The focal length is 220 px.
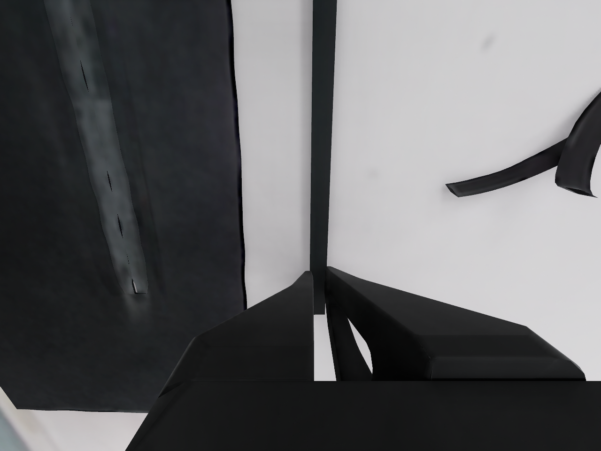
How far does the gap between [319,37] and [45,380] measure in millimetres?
233

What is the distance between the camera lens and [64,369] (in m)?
0.128

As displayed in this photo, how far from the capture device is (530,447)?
0.021m

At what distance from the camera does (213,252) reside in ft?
0.339

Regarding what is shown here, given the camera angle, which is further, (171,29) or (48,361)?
(48,361)

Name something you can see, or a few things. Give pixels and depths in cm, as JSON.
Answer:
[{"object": "loose black strip", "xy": [511, 174], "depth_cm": 8.9}, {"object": "thin black strip", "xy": [319, 207], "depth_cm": 9.3}]

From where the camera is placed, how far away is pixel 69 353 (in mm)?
124

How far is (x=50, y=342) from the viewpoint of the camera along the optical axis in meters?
0.122

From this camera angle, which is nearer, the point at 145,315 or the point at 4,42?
the point at 4,42

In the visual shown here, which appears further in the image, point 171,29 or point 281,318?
point 171,29

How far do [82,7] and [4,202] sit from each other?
9.0 cm

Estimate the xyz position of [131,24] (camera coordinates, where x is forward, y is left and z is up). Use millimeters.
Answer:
(76, 60, 71)

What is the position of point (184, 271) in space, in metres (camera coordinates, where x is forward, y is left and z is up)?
(0.106, 0.057, -0.023)

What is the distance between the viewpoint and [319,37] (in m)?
0.075

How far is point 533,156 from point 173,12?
14.8 centimetres

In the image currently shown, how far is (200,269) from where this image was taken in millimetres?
106

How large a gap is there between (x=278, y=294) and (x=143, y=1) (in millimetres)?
108

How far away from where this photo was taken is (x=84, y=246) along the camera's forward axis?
103 mm
